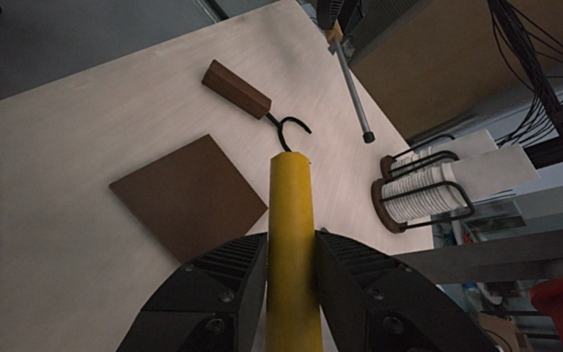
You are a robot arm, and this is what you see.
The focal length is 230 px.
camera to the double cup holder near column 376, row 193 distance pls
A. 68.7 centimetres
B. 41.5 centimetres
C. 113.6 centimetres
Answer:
B
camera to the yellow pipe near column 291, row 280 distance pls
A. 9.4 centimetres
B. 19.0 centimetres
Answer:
A
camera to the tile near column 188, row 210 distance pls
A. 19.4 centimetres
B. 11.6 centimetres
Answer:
A
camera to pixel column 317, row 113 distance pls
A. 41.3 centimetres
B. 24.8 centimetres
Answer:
A
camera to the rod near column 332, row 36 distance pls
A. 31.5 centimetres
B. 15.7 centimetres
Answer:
A
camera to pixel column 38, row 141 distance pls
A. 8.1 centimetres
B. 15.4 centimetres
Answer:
B
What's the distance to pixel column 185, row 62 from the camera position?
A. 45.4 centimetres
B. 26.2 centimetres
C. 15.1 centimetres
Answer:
B
